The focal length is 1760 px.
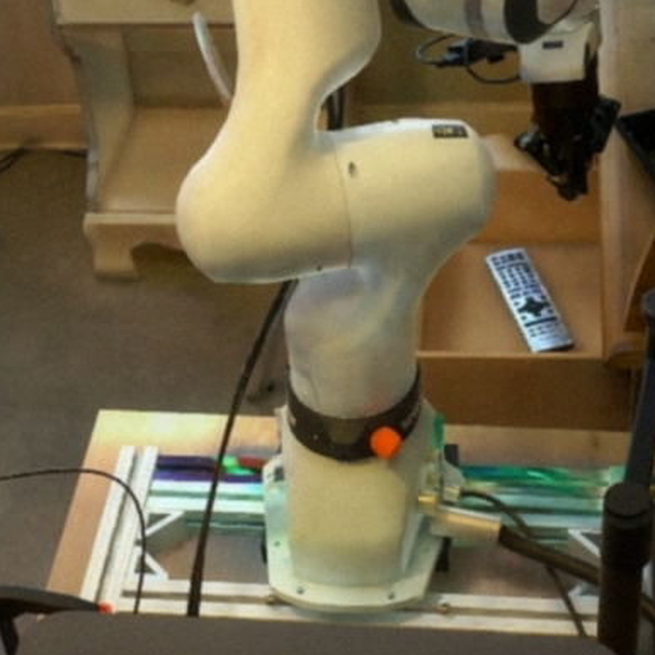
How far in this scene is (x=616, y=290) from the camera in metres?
1.857

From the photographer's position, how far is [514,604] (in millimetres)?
1538

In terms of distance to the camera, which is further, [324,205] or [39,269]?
[39,269]

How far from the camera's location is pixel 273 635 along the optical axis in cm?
130.8

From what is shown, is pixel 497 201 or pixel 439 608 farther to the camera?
pixel 497 201

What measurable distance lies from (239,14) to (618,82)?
0.878 m

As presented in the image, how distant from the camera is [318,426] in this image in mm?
1504

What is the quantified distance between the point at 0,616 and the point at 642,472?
576mm

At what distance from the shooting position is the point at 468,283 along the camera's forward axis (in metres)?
2.127

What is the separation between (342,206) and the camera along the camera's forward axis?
1.352 m

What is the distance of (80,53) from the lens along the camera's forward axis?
9.507ft

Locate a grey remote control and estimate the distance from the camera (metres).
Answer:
[531,318], 2.038 metres

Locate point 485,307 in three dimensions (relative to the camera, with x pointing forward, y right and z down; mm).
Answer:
(2094, 188, -24)

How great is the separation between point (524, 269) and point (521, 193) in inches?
3.64

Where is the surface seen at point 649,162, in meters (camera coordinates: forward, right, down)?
(1.925, 0.351, -0.180)

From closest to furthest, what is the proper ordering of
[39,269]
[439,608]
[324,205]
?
[324,205] → [439,608] → [39,269]

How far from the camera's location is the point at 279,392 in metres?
2.888

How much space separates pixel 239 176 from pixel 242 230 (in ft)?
0.136
